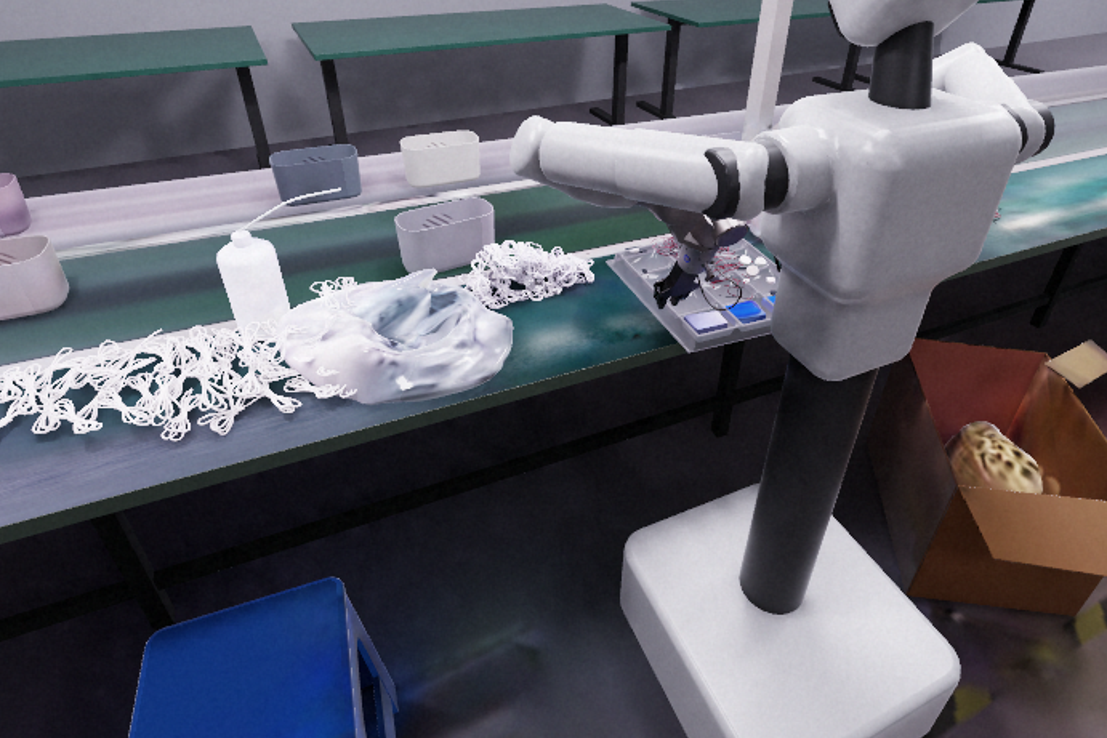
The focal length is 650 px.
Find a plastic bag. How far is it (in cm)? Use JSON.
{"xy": [375, 344], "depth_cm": 108.8}
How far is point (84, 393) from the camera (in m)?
1.057
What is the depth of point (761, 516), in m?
1.174
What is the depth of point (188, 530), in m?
1.677
